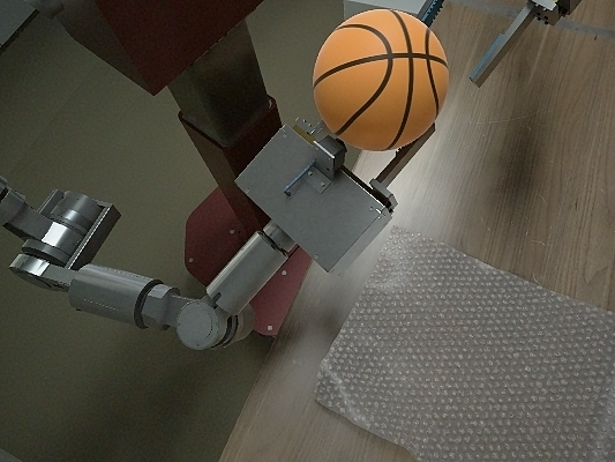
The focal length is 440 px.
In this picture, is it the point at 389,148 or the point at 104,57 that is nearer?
the point at 389,148

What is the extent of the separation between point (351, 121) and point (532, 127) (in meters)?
0.487

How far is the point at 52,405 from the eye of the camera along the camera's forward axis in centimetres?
147.6

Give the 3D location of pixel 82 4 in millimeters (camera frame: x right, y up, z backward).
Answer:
(-234, 236, -468)

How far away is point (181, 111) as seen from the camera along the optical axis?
0.798 metres

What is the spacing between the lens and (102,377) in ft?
4.908

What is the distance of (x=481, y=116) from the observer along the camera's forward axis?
734 mm

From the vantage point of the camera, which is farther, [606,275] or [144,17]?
[606,275]

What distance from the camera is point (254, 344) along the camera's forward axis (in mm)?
1480

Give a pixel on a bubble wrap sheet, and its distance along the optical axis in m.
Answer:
(460, 389), 0.564 m

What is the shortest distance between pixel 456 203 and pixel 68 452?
1.428m

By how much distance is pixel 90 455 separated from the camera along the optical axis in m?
1.399

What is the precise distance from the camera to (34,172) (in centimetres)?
188.2

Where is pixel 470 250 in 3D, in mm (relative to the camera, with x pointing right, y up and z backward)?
(239, -28, -641)

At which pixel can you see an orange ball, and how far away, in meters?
(398, 97), 0.346 meters

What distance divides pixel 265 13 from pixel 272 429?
2.026 m

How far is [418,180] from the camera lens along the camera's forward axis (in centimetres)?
69.8

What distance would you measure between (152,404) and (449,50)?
1.332 m

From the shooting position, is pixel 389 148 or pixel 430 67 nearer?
pixel 430 67
